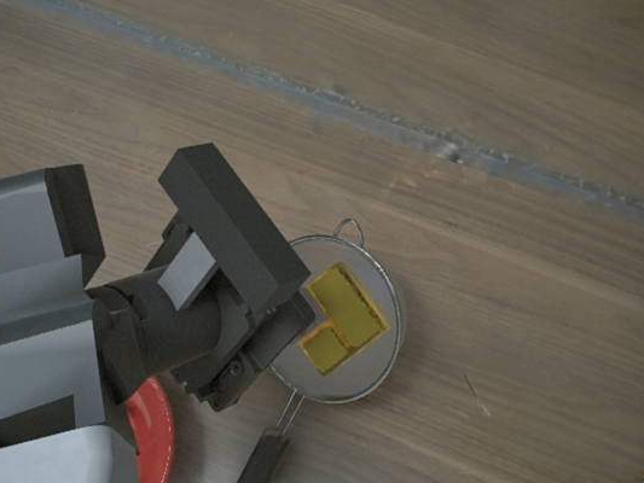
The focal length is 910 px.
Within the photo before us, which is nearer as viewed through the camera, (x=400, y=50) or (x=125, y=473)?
(x=125, y=473)

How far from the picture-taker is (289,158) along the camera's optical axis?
802 mm

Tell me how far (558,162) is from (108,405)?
52.4 cm

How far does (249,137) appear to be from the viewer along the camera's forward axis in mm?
811

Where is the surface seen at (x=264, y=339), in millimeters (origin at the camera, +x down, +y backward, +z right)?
(58, -532, -34)

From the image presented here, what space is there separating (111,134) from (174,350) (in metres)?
0.378

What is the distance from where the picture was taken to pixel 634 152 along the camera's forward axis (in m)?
0.790

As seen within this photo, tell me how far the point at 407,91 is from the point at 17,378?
52.8 cm

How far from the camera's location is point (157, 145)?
813 mm

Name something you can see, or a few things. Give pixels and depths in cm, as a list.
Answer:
- yellow block [346,326]: 69.2 cm

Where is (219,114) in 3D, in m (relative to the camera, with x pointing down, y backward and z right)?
(-0.115, -0.821, -0.093)

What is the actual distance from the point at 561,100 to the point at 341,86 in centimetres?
19.6

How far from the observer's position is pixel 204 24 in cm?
85.5

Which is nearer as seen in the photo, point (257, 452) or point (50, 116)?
point (257, 452)

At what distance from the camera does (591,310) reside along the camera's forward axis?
29.25 inches

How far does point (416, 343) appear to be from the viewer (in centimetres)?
74.0

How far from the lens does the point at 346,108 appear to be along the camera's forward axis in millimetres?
817

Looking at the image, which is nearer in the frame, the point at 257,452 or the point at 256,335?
the point at 256,335
